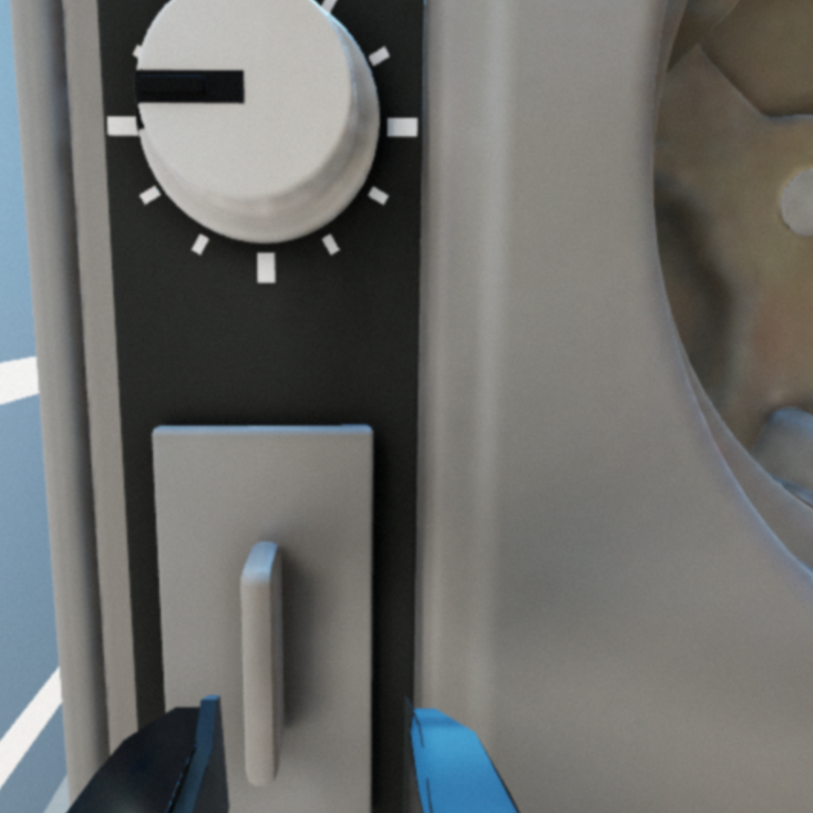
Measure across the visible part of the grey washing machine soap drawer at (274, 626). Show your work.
Actual span: about 4.9 cm
Edge pixels: (161, 626), (372, 626)
Apparent span = 372 - 161 = 211 px
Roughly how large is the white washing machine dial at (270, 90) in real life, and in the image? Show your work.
Actual span: about 4.6 cm
Edge pixels: (167, 194), (338, 23)
Apparent span = sqrt((338 - 167)^2 + (194 - 23)^2) = 242 px
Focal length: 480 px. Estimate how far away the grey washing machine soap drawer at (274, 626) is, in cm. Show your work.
Depth = focal length * actual span / apparent span = 480 * 4.9 / 211 = 11.1 cm
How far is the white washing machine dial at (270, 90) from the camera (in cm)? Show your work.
Depth = focal length * actual span / apparent span = 480 * 4.6 / 242 = 9.1 cm
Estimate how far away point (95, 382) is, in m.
0.11
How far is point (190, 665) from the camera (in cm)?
11.2
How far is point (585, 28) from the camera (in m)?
0.09
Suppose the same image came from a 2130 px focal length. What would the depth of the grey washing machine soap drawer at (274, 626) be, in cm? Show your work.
Depth = focal length * actual span / apparent span = 2130 * 4.9 / 211 = 49.5 cm
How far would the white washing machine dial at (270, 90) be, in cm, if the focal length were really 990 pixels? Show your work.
Depth = focal length * actual span / apparent span = 990 * 4.6 / 242 = 18.8 cm
